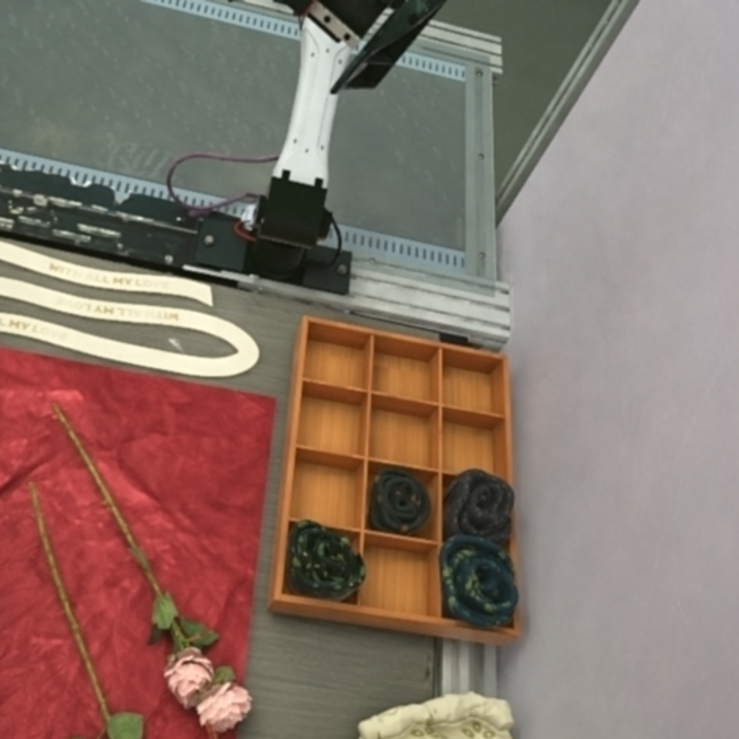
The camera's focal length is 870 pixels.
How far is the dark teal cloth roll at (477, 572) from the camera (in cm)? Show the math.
Real span ≈ 9.3 cm
Edge pixels: (475, 536), (482, 628)
Span in pixels = √((482 - 475)² + (628 - 536)²) = 92 px
Depth = focal length · real span / span in pixels = 870 · 9.3 / 92 = 87.9 cm
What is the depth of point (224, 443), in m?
0.98
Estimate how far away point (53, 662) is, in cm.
82.8
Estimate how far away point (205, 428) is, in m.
0.98
